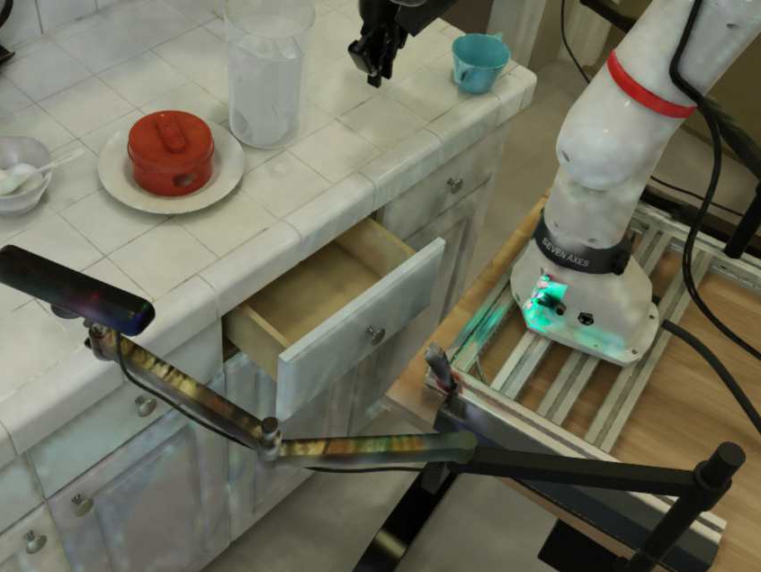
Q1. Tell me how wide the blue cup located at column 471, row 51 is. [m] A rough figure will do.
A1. 0.1 metres

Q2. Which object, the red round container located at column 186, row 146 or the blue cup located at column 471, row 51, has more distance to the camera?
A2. the blue cup

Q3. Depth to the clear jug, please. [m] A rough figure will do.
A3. 1.3 metres

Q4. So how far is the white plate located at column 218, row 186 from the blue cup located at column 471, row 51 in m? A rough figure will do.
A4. 0.5 metres

